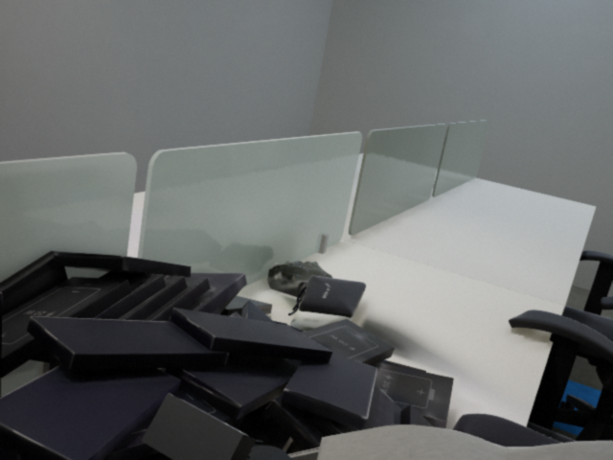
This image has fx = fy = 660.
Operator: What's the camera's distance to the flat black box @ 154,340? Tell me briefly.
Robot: 697 mm from the camera.
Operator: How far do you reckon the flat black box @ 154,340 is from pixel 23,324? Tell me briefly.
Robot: That's roughly 147 mm.
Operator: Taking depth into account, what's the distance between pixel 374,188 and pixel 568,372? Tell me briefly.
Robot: 794 mm
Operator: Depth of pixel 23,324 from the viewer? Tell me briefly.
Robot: 713 mm.
